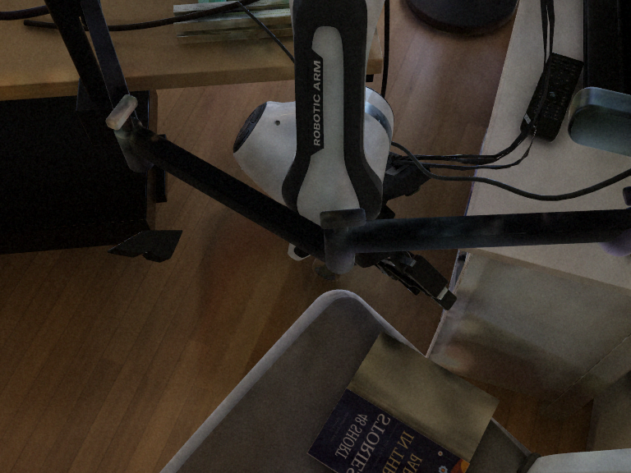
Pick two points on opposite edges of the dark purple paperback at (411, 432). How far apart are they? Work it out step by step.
Actual span ≈ 18.9 cm
Edge pixels: (343, 392), (469, 466)
Apparent span = √((469 − 343)² + (466 − 392)²) = 146 px
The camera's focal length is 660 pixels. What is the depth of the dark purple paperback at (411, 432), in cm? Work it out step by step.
Distance from the camera = focal length × actual span / apparent span = 660 × 18.9 / 146 = 85.4 cm
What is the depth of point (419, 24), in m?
1.979
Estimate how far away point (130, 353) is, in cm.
148.1
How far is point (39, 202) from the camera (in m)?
1.397
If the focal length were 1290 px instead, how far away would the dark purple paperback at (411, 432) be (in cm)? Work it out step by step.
Distance from the camera = focal length × actual span / apparent span = 1290 × 18.9 / 146 = 167.0 cm
